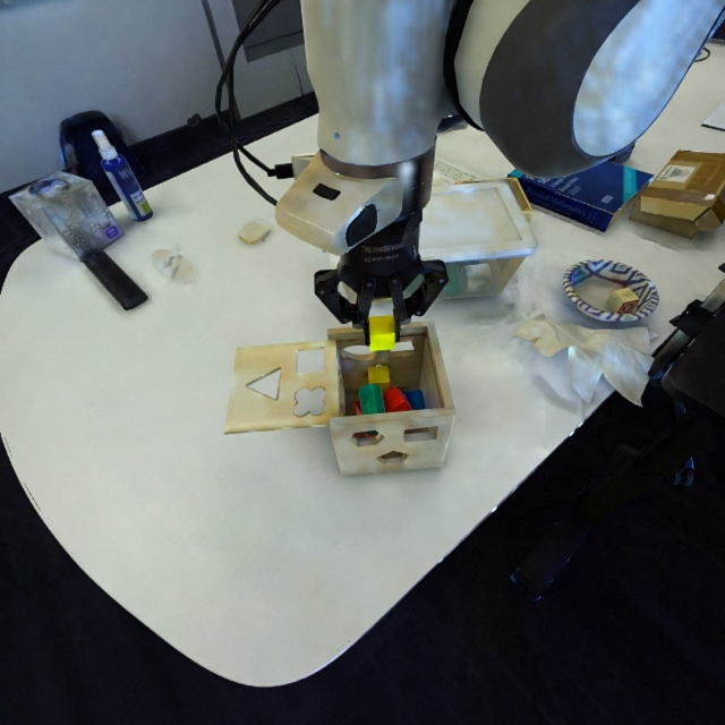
The scene depth at the wooden shape sorter cube at x=428, y=441 is 47.7 centimetres.
Relative to the small yellow cube at x=380, y=324, the plastic bin at x=472, y=275 is further back by 21.2 centimetres.
The camera sees the tissue box at x=62, y=211 at a depth of 78.8 centimetres.
As far as I can tell, the patterned bowl at x=585, y=276 is 73.1 centimetres from the camera.
Between the surface at x=18, y=526 and the brown cardboard box at x=672, y=207, the one that lies farther from the camera is the surface at x=18, y=526.
Seen from the camera, the surface at x=281, y=145 lies further off than the surface at x=615, y=316 by about 50.6 centimetres.
The surface at x=494, y=104 lies at a distance from the tissue box at x=62, y=211 of about 89.4 centimetres.
Between the plastic bin at x=472, y=275 and the wooden shape sorter cube at x=428, y=441, the distance is 33.4 centimetres.
